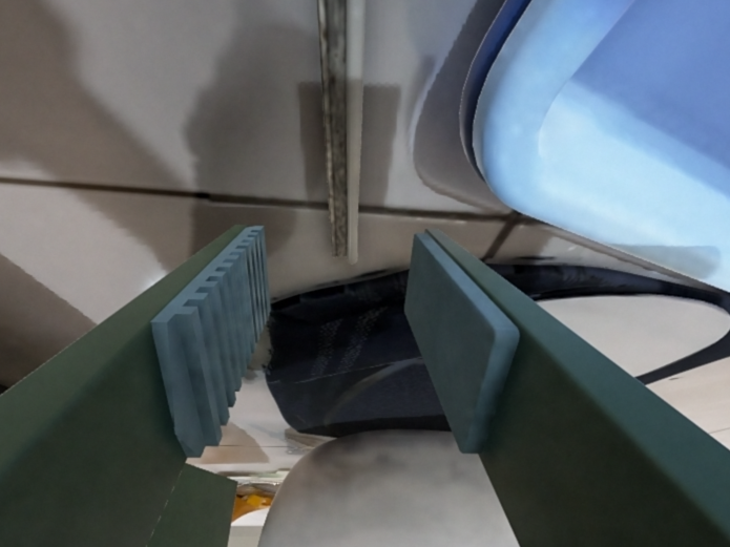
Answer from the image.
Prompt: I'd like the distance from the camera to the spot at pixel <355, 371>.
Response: about 208 millimeters

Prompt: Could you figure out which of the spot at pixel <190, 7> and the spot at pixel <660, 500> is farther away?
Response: the spot at pixel <190, 7>

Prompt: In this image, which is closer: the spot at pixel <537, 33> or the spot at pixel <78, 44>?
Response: the spot at pixel <537, 33>

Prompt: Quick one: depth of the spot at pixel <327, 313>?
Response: about 155 millimeters

